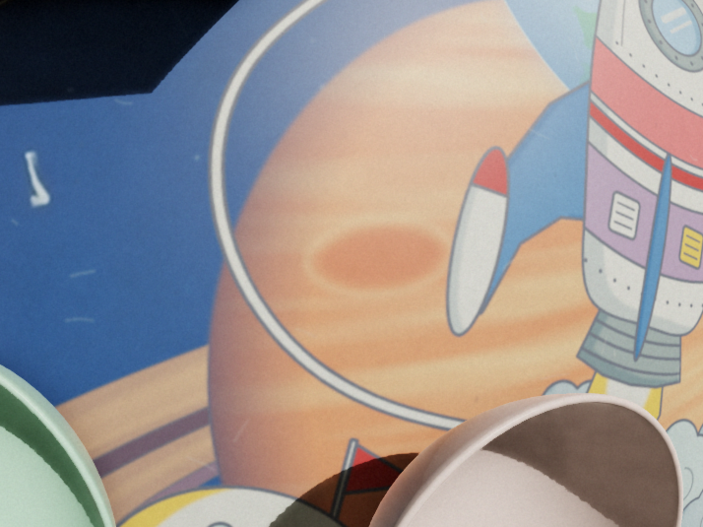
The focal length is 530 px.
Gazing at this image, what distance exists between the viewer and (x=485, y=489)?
0.356ft

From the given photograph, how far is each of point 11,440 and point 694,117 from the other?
0.22 meters

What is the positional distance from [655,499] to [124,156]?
14.2cm

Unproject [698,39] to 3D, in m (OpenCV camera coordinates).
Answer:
(0.124, -0.086, 0.156)

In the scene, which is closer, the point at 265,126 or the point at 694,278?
the point at 265,126

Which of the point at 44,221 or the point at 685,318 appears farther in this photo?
the point at 685,318

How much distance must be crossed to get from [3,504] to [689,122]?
230mm

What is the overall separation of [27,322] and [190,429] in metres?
0.05

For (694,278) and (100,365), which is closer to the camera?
(100,365)

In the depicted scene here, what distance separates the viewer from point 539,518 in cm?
11.1

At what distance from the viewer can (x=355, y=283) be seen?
0.409 ft

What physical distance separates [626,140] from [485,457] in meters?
0.10

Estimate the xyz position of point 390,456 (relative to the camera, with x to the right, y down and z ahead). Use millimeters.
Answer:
(9, 47, 125)

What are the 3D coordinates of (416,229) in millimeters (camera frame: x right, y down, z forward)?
(16, -8, 128)

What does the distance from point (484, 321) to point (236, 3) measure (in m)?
0.10

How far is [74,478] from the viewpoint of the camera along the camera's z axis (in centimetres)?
9.8

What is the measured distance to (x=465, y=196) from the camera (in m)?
0.13

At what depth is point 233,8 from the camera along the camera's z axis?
0.395ft

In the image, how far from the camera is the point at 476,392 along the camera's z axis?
130mm

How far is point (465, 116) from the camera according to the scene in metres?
0.13

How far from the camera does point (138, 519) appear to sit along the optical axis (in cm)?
11.0
